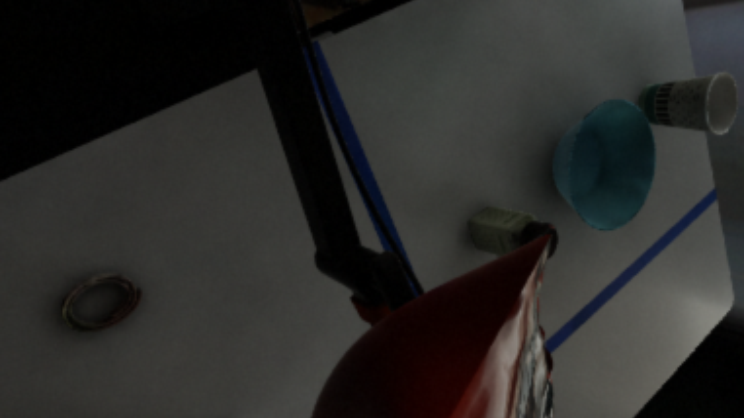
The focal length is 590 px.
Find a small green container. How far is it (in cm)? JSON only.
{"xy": [495, 231], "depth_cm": 67.7}
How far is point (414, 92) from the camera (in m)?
0.65
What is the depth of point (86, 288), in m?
0.48
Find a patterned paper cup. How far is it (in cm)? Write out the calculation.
Pixel: (713, 114)
Edges: (688, 78), (688, 128)
Apparent size = 128 - 78 = 50 px
Actual size ≈ 7.0 cm
Distance = focal length * actual size / apparent size = 590 * 7.0 / 50 = 82.6 cm
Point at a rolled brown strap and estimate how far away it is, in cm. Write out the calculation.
Pixel: (127, 309)
Edges: (88, 277), (112, 326)
Apparent size = sqrt((112 - 88)^2 + (326 - 277)^2) = 55 px
Actual size ≈ 4.6 cm
Distance = focal length * actual size / apparent size = 590 * 4.6 / 55 = 49.3 cm
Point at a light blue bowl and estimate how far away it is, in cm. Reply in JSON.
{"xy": [594, 165], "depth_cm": 84.3}
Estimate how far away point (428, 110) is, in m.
0.67
